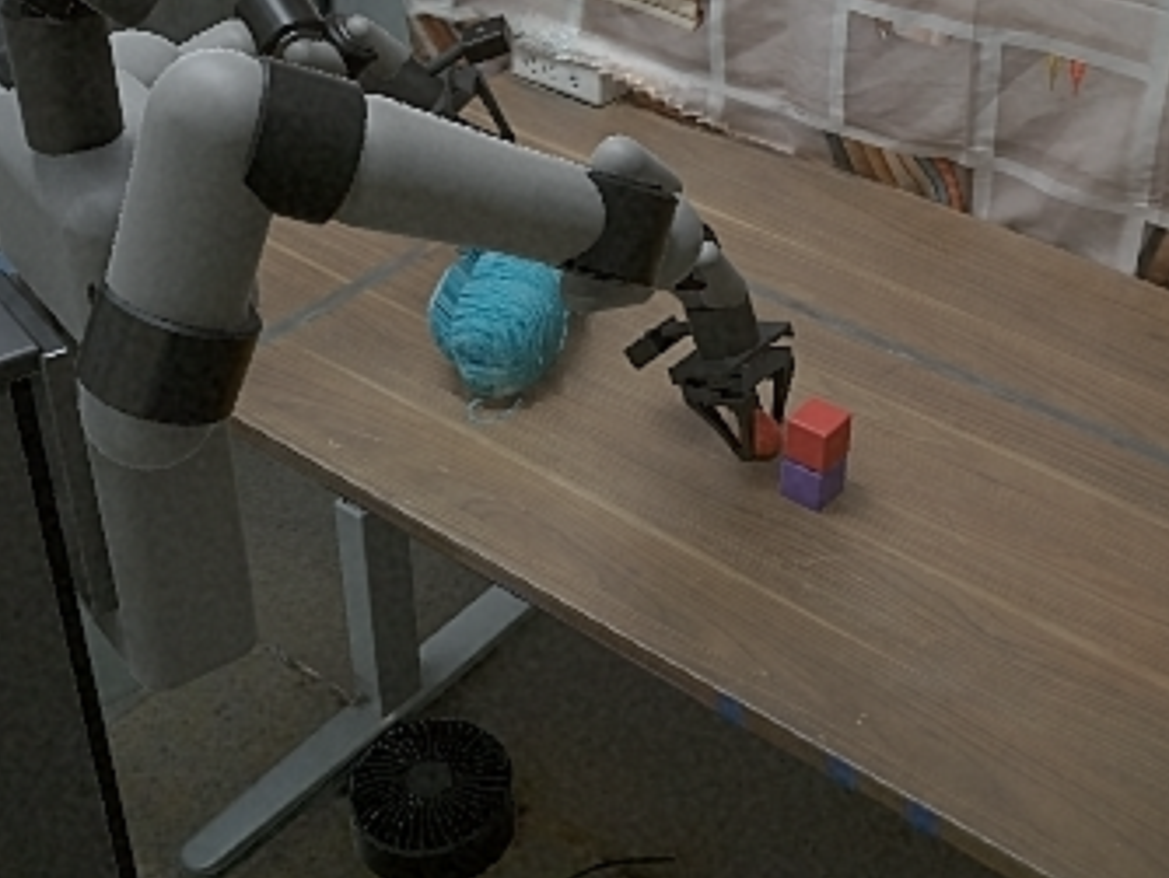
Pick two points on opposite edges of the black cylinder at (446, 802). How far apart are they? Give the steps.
True span ≈ 20.5 cm
Edge pixels: (350, 811), (514, 796)
Apparent span = √((514 - 350)² + (811 - 796)²) = 165 px
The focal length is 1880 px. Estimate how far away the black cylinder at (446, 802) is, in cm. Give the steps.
Depth = focal length × true span / apparent span = 1880 × 20.5 / 165 = 233.6 cm
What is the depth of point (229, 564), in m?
1.317
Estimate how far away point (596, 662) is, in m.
2.677
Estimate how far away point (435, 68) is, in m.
1.714
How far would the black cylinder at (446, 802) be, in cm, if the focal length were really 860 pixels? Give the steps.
Depth = focal length × true span / apparent span = 860 × 20.5 / 165 = 106.8 cm
